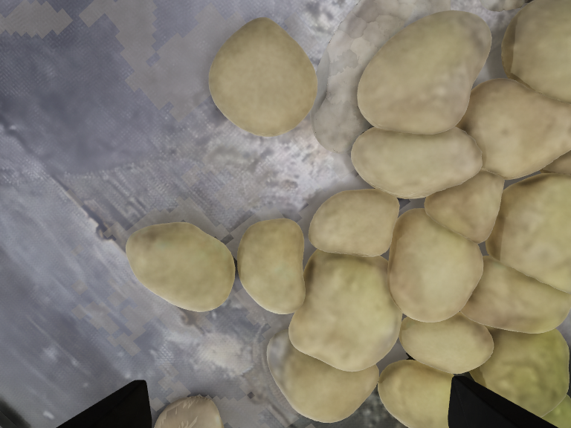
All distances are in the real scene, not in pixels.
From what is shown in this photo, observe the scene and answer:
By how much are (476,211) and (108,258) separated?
25.6cm

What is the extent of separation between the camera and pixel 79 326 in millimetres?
348

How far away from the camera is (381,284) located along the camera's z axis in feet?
0.97

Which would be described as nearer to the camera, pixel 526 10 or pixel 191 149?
pixel 526 10

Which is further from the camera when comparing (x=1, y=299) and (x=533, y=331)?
(x=1, y=299)

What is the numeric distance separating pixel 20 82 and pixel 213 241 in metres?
0.17

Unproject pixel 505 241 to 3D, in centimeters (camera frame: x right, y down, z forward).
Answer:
(14.1, 1.7, 28.9)

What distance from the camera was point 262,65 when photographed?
0.843 feet

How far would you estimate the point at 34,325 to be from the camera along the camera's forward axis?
348 mm

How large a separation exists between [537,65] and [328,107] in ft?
0.40

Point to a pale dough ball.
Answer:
(253, 67)

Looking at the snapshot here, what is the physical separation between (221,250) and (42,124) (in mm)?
151

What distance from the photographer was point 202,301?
0.956ft

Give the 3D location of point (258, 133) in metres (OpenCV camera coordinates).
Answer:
(-0.017, -0.050, 0.280)

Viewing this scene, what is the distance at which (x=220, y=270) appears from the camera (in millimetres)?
295

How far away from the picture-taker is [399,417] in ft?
1.07

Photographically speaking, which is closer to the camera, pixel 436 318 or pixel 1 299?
pixel 436 318

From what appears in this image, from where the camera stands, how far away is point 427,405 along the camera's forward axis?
314 mm
